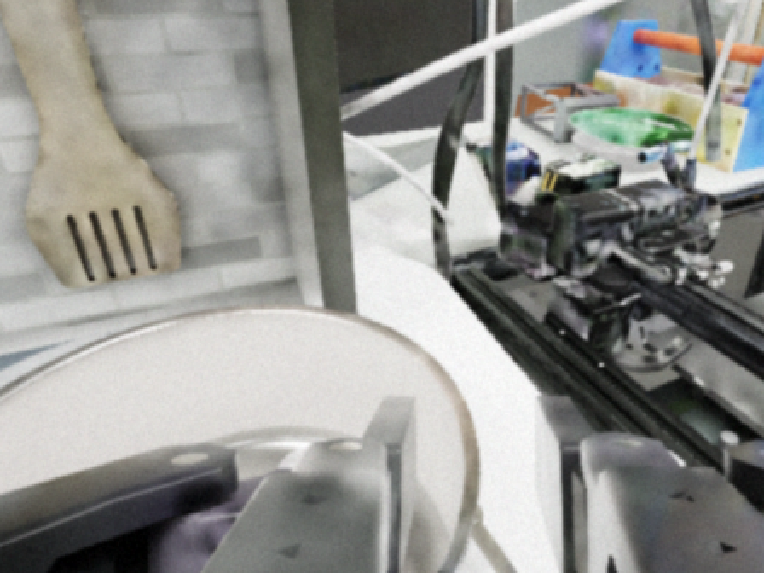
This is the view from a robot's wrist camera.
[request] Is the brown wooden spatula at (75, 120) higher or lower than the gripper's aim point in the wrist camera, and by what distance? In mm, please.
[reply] 98 mm up.
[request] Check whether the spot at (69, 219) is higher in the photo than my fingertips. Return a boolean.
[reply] True.
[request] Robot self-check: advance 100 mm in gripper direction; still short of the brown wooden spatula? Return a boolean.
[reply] False
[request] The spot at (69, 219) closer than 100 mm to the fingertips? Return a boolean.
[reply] False
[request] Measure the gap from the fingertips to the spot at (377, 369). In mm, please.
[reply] 51 mm.
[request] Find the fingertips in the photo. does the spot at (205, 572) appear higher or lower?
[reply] Lower.
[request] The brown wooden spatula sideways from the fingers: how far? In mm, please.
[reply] 150 mm left.
